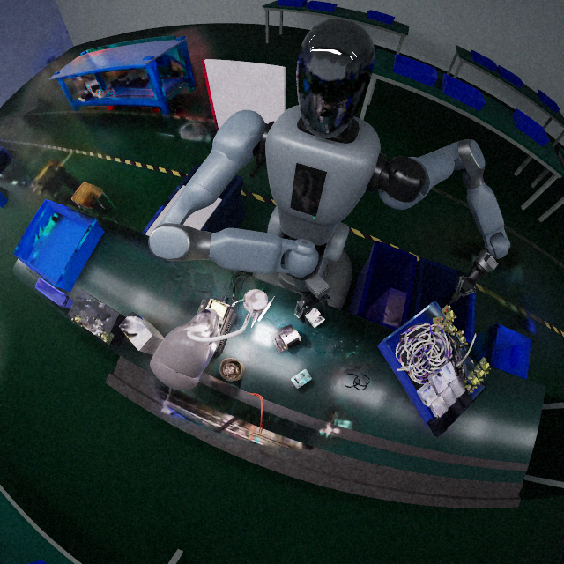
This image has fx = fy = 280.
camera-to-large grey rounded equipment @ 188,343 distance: 685 mm
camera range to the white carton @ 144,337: 806 mm
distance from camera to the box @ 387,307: 1345 mm
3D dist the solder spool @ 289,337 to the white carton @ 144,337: 481 mm
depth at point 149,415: 1470 mm
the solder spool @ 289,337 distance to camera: 906 mm
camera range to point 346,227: 915 mm
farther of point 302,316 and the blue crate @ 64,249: the blue crate @ 64,249
